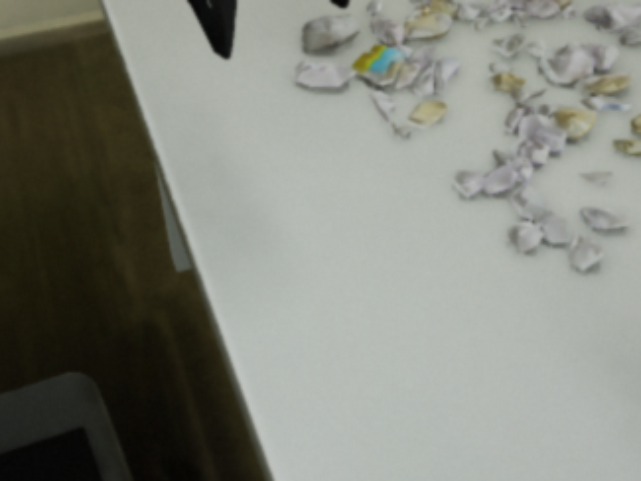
How far from the camera would you say the spot at column 58, row 383 is?
(A) 159 centimeters
(B) 250 centimeters
(C) 101 centimeters
A
is the yellow-tan narrow fragment @ column 614, row 87 nearer to camera compared to the pale grey slender fragment @ column 590, row 217
(A) Yes
(B) No
B
How far are the pale grey slender fragment @ column 590, row 217 and the spot at column 58, row 383 from each other?
(A) 68 centimeters
(B) 155 centimeters
(C) 102 centimeters
C
Estimate the camera's range to the spot at column 52, row 444.
(A) 557 centimeters
(B) 1074 centimeters
(C) 288 centimeters
(D) 149 centimeters
D
quick q: the spot at column 531, row 209 farther from cam than the spot at column 322, row 77?
(A) Yes
(B) No
B
Could you estimate how far the spot at column 52, row 424 is from the camera?
(A) 153 centimeters
(B) 81 centimeters
A
The yellow-tan narrow fragment @ column 614, row 87 is how far from the spot at column 405, row 52?
(A) 17 centimeters
(B) 12 centimeters
A
